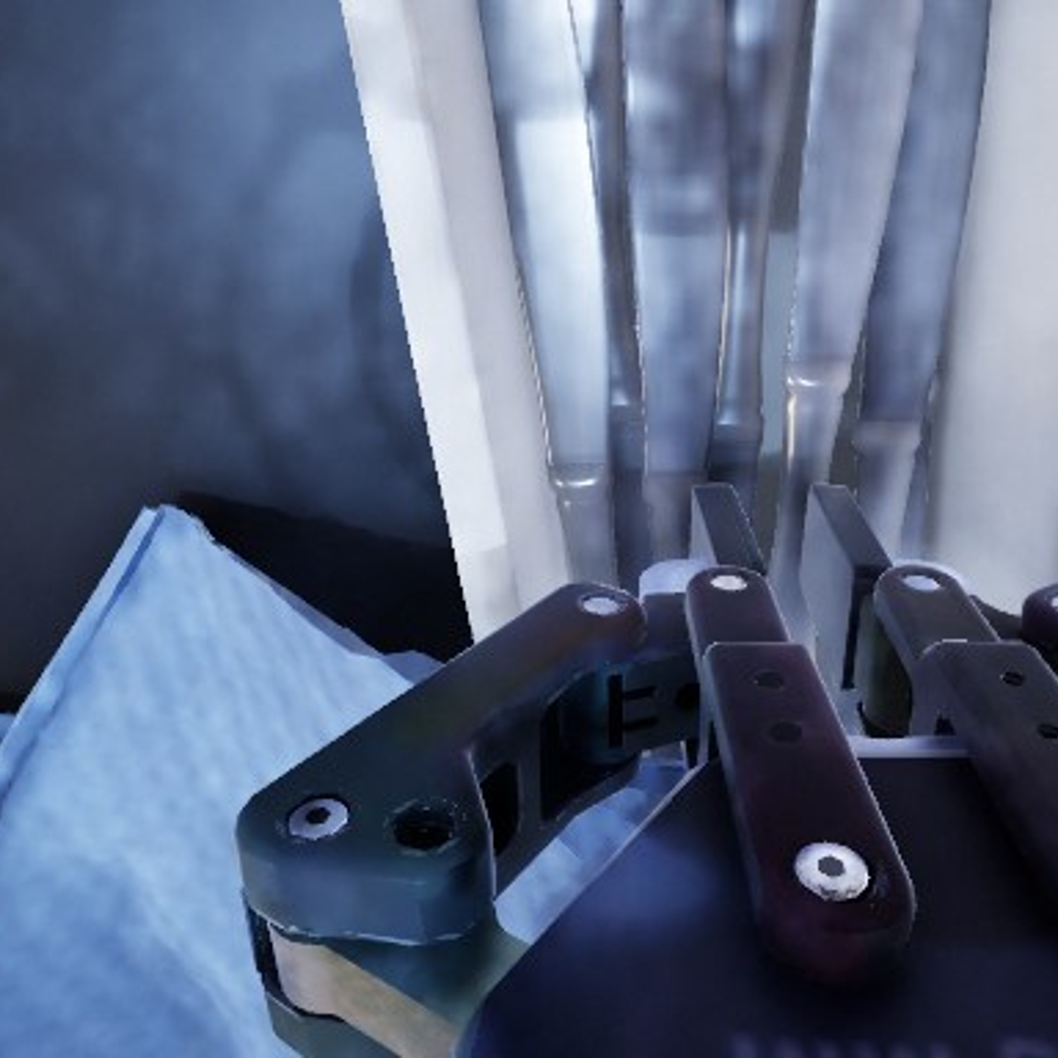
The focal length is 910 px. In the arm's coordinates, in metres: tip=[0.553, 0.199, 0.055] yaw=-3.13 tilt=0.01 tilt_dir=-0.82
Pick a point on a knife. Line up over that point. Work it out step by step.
Knife: at (533, 144)
Going straight down, the gripper lands at: (752, 499)
Offset right in the image ≈ -0.042 m
Offset up in the image ≈ 0.066 m
Image right, in the arm's axes = (cos(yaw), sin(yaw)) = (cos(-3.13), sin(-3.13)) = (-1.000, -0.012)
Image up, in the arm's axes = (-sin(yaw), cos(yaw)) = (0.012, -1.000)
Move = offset right · image right + offset up · image up = -0.042 · (-1.000, -0.012) + 0.066 · (0.012, -1.000) = (0.043, -0.065) m
Target = tip + move = (0.553, 0.199) + (0.043, -0.065) = (0.596, 0.134) m
Distance to move = √(0.043² + (-0.065)²) = 0.078 m
Already lined up (within 0.02 m)? 0.078 ≥ 0.02, so no
